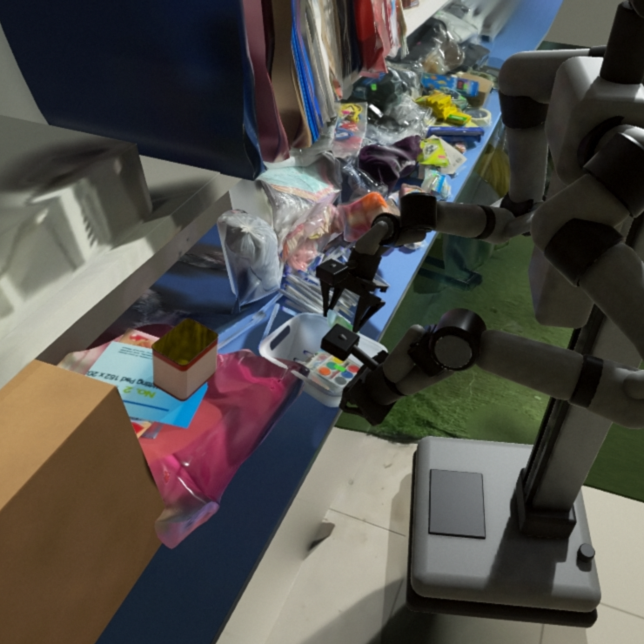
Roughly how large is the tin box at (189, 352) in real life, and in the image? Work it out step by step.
Actual size ≈ 14.1 cm
Edges: (154, 385), (213, 331)
Size in the image = √((213 - 154)² + (385 - 331)²) = 80 px
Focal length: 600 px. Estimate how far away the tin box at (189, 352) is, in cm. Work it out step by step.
Distance from the camera = focal length · actual size / size in the image = 600 · 14.1 / 80 = 105.8 cm
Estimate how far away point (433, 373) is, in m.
0.788
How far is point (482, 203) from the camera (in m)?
2.480
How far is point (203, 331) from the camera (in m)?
1.071
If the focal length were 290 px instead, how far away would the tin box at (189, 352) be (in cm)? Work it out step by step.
Distance from the camera = focal length · actual size / size in the image = 290 · 14.1 / 80 = 51.1 cm
